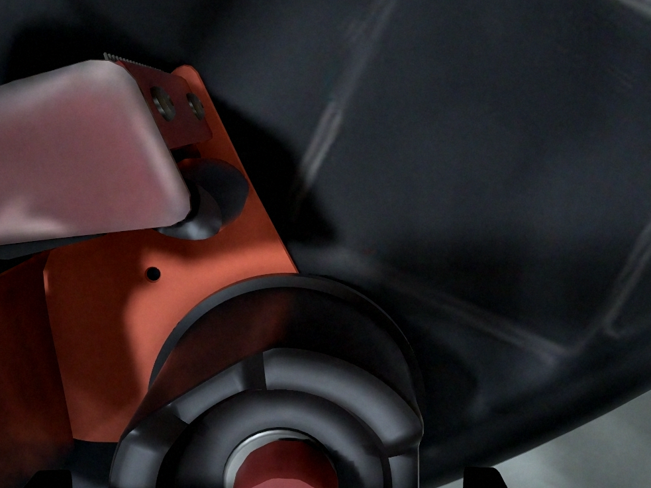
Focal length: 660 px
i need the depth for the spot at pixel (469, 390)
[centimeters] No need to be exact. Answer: 21 centimeters.
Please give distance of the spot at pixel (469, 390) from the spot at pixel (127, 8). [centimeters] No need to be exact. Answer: 15 centimeters.
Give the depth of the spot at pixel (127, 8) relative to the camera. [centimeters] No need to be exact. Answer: 18 centimeters.
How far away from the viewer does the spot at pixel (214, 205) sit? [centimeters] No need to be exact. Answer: 13 centimeters.
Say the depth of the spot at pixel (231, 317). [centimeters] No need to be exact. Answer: 18 centimeters.
